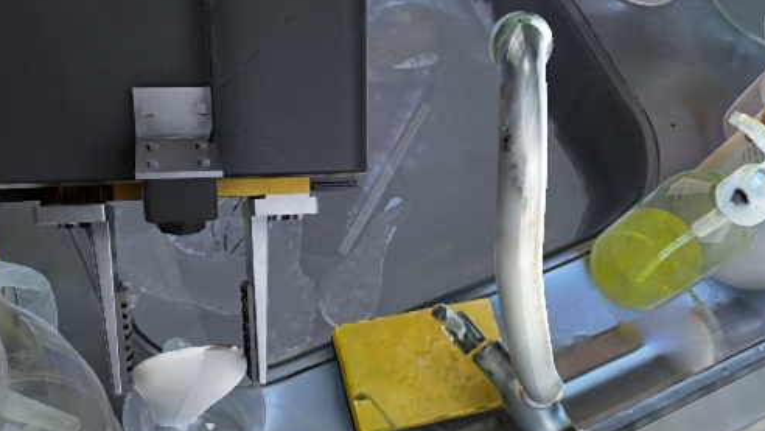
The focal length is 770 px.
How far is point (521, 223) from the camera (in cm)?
26.1
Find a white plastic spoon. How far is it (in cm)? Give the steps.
Pixel: (207, 380)
Edges: (143, 398), (242, 378)
Apparent span = √((242 - 143)² + (398 - 378)²) = 101 px
True span ≈ 4.3 cm
Depth = focal length · true span / apparent span = 770 · 4.3 / 101 = 32.8 cm
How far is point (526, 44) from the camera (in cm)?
26.5
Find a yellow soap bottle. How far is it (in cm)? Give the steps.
Pixel: (641, 262)
Edges: (667, 179), (738, 257)
Apparent span = √((738 - 667)² + (257 - 179)²) = 105 px
True span ≈ 6.2 cm
Depth = focal length · true span / apparent span = 770 · 6.2 / 105 = 45.5 cm
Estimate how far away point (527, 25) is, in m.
0.274
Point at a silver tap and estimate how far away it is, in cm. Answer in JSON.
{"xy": [520, 266], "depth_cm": 26.9}
